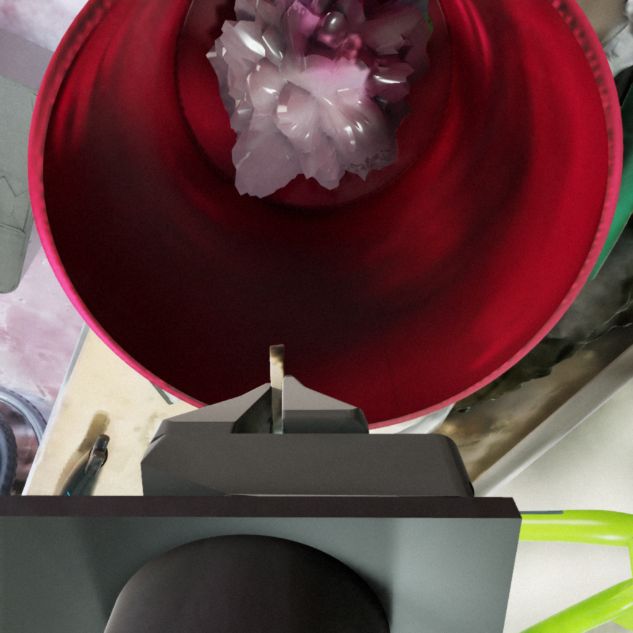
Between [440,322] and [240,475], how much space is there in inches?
7.09

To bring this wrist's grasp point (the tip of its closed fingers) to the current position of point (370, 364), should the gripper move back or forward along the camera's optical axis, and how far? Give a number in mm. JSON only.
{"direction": "forward", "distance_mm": 73}

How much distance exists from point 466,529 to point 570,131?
0.534 feet

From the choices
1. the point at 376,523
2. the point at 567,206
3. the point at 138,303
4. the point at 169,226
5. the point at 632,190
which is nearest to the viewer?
the point at 376,523

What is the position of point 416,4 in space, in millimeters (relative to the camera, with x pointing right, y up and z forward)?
(51, 159, 294)

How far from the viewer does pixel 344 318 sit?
31.6 cm

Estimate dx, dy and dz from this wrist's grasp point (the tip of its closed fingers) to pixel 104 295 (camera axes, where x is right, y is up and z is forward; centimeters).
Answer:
(-7.1, 3.7, 1.7)

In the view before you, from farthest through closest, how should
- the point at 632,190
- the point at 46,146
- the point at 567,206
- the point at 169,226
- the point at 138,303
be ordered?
the point at 632,190 → the point at 169,226 → the point at 138,303 → the point at 567,206 → the point at 46,146

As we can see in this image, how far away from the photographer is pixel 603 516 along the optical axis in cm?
40.4

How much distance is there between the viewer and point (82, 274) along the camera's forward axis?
21.8 centimetres

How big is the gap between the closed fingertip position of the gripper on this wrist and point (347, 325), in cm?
10.6

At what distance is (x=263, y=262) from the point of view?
348 mm

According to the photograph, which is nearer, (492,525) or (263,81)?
(492,525)

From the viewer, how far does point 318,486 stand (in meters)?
0.119

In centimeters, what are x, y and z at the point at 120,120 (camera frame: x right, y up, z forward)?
(-8.7, 8.7, 25.6)

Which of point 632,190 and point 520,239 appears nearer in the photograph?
point 520,239

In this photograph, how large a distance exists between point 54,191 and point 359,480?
0.147 m

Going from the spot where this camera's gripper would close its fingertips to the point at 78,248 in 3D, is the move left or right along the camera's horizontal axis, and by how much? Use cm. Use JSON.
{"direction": "left", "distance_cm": 7.6}

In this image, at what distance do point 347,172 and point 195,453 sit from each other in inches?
11.41

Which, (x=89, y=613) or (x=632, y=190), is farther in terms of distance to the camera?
(x=632, y=190)

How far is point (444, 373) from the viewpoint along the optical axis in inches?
10.31

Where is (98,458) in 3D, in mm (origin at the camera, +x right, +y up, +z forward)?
(-196, -127, 519)

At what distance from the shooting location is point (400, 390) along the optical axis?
0.267 metres

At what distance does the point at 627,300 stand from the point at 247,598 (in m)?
0.434

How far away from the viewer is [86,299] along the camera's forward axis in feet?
0.713

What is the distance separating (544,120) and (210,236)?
0.185 meters

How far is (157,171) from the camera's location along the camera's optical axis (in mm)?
303
